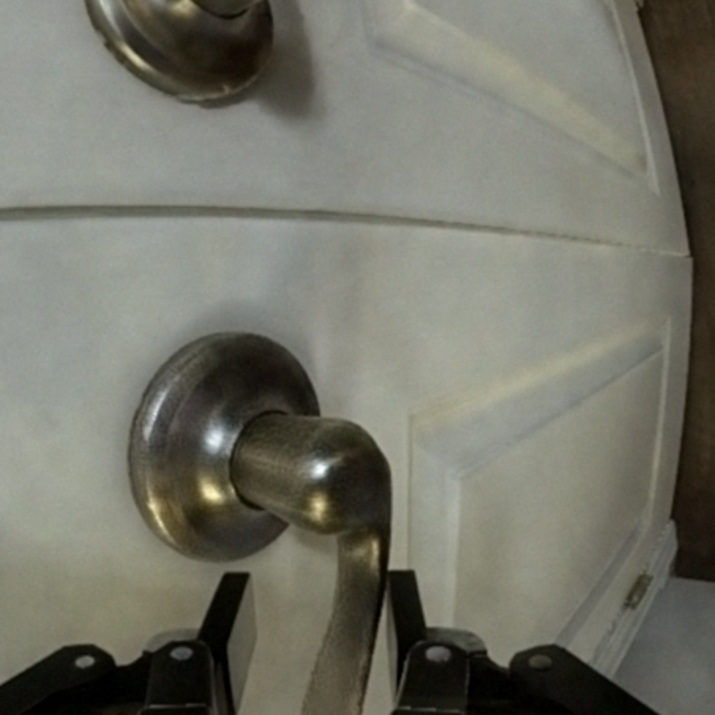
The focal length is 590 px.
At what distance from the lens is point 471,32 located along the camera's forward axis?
11.77 inches

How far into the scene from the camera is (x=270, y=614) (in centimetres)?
18.7

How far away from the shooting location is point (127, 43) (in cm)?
13.3

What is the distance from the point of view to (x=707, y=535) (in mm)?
896

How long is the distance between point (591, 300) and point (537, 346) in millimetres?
108

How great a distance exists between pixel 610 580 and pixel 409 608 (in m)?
0.588

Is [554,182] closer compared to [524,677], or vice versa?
[524,677]

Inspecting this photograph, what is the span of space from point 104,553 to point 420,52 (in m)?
0.262

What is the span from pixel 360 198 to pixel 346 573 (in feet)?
0.429

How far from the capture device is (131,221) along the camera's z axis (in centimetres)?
13.8

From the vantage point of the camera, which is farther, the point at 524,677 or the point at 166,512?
the point at 166,512

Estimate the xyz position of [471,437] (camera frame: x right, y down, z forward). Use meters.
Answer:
(0.059, 0.041, 0.300)

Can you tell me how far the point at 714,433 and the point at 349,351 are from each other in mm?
917

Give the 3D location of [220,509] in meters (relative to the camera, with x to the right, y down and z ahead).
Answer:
(-0.036, 0.040, 0.150)

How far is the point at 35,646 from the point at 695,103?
1075mm

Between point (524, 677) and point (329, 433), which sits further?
point (329, 433)

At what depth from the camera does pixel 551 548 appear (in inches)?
16.00

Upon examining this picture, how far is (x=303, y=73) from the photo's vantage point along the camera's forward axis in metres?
0.192

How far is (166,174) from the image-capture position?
0.149m

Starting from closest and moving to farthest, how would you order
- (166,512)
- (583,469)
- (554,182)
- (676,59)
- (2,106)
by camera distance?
(2,106), (166,512), (554,182), (583,469), (676,59)

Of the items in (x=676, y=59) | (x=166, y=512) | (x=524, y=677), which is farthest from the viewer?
(x=676, y=59)

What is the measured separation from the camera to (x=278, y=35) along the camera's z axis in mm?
183

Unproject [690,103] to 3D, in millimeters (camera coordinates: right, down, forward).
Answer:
(559, -430, 825)
